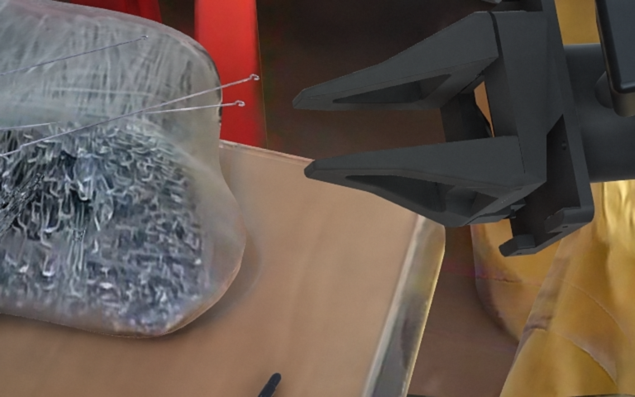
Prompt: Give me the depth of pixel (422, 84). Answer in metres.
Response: 0.804 metres.

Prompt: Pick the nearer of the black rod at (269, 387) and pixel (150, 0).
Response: It looks like the black rod at (269, 387) is nearer.

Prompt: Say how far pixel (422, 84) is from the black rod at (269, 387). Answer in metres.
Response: They're about 0.144 metres apart.

